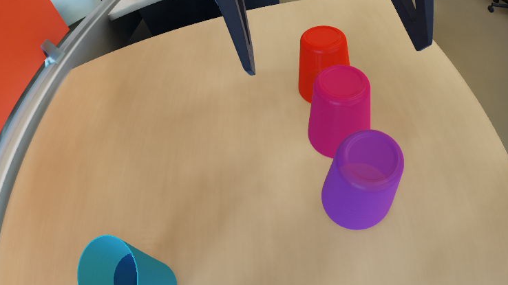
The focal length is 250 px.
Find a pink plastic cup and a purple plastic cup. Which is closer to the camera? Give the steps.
Pink plastic cup: pixel (344, 104), depth ≈ 21.3 cm
Purple plastic cup: pixel (376, 172), depth ≈ 16.6 cm
Depths: 16.6 < 21.3
Answer: purple plastic cup
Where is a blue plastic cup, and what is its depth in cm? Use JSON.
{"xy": [122, 268], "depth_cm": 19.4}
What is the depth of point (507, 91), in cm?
101.4
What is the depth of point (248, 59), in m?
0.109
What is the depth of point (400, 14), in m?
0.122
